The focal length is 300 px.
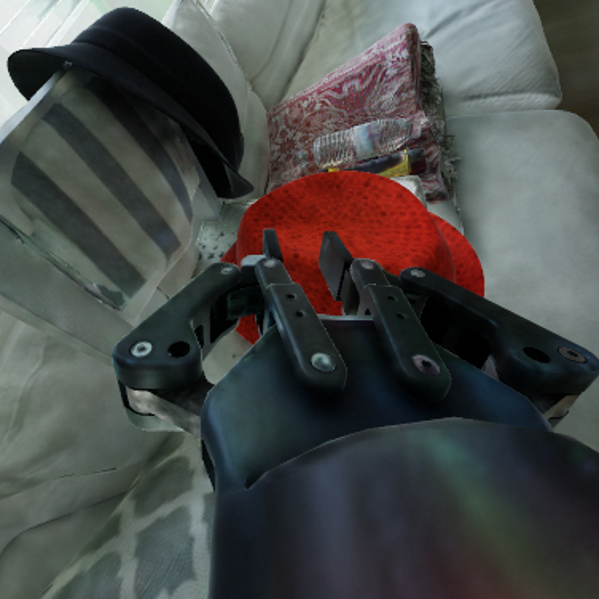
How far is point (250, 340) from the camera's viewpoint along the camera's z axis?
304 mm

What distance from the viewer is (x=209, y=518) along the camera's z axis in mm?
366

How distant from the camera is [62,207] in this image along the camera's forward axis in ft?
0.554

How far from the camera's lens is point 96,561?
36.8cm

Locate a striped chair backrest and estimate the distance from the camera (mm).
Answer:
(110,174), 195 mm

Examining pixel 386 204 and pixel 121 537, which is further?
pixel 121 537

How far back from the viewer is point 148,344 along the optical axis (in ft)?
0.260

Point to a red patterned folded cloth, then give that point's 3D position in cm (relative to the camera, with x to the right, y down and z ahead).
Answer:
(384, 80), at (16.1, -44.0, 56.2)

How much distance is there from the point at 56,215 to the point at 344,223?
0.716ft

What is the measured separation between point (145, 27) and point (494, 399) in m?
0.350

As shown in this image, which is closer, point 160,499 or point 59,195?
point 59,195

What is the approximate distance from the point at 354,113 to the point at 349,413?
27.30 inches

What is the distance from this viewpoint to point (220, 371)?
30.6 cm

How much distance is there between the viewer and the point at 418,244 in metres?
0.239

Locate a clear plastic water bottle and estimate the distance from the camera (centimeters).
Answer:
(395, 134), 54.7 centimeters

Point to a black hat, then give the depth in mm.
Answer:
(195,105), 246 mm

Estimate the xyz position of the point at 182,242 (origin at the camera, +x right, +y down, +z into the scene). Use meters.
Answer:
(-0.114, -0.058, 0.264)

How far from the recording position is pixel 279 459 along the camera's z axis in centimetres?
6.7

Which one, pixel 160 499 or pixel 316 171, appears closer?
pixel 160 499

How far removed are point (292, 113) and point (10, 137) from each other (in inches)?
24.56

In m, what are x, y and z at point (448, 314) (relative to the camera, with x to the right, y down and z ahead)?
(0.055, 0.002, 0.133)
